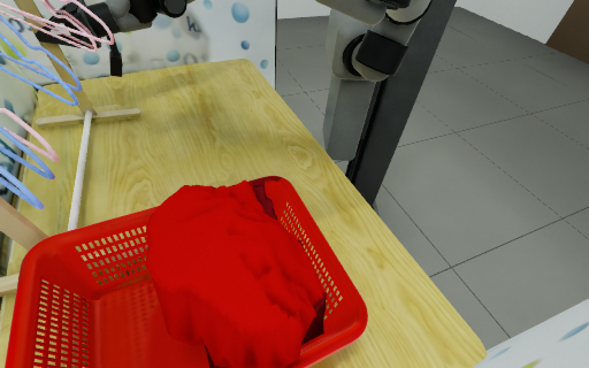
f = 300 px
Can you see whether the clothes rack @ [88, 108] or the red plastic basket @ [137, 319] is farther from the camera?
the clothes rack

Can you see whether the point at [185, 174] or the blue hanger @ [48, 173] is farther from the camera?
the point at [185, 174]

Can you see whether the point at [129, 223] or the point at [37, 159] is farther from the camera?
the point at [129, 223]

